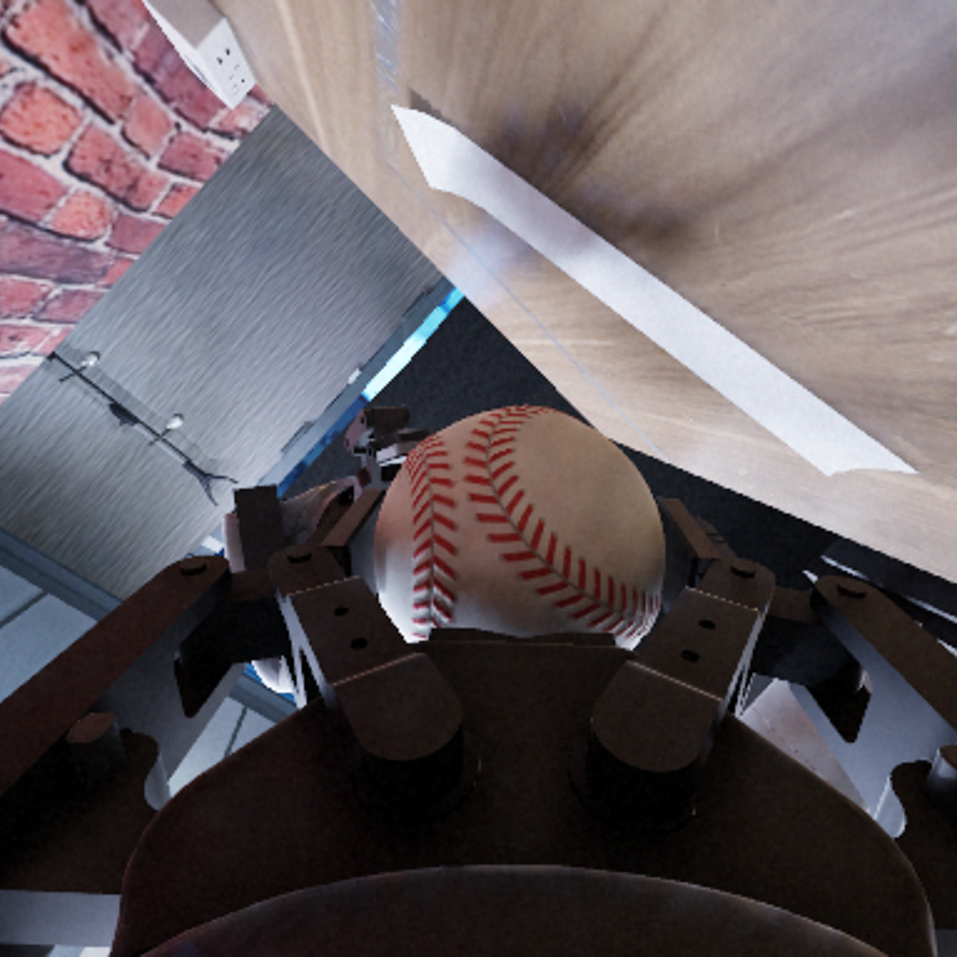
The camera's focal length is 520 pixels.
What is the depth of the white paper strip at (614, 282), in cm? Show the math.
Physical size ~ 37.0 cm
Opposite edges: (401, 126), (867, 468)
Size in the image = sqrt((867 - 401)**2 + (468 - 126)**2) = 578 px
Distance from the camera = focal length * physical size / size in the image = 520 * 37.0 / 578 = 33.3 cm
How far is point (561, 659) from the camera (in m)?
0.081
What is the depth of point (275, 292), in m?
1.756
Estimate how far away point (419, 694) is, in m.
0.062
